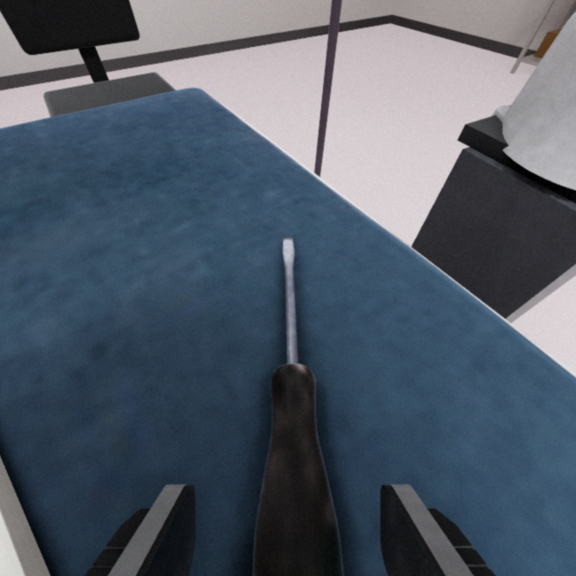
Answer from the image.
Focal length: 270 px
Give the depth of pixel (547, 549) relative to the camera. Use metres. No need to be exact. 0.10 m.
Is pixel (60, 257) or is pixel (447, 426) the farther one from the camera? It would be pixel (60, 257).
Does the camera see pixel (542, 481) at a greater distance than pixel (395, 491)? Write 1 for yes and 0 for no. 1
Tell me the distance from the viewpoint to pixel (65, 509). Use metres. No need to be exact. It's about 0.10 m away.
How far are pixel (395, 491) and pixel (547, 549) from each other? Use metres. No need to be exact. Best guess: 0.09 m.
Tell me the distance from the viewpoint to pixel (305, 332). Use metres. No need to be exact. Estimated at 0.15 m.
